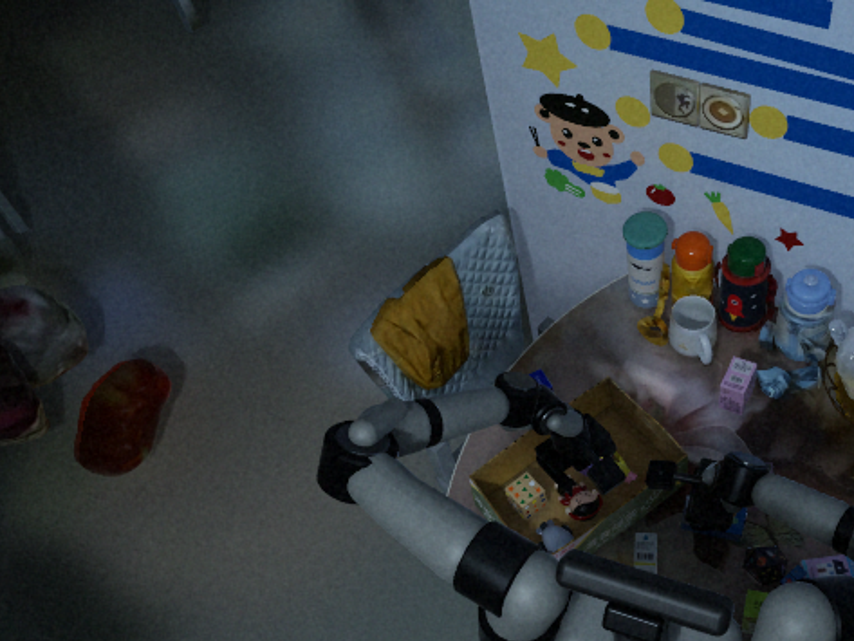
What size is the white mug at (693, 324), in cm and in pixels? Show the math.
Physical size ≈ 11.0 cm
Edge pixels: (689, 355), (697, 296)
Size in pixels = √((697 − 689)² + (355 − 296)²) = 60 px
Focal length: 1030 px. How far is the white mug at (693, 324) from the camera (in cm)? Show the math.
Distance from the camera = focal length × physical size ÷ size in pixels = 1030 × 11.0 ÷ 60 = 188.8 cm
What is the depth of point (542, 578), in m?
1.070
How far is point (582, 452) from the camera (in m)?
1.500
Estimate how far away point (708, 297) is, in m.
1.913
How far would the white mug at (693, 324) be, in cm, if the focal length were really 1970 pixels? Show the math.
Distance from the camera = focal length × physical size ÷ size in pixels = 1970 × 11.0 ÷ 60 = 361.2 cm
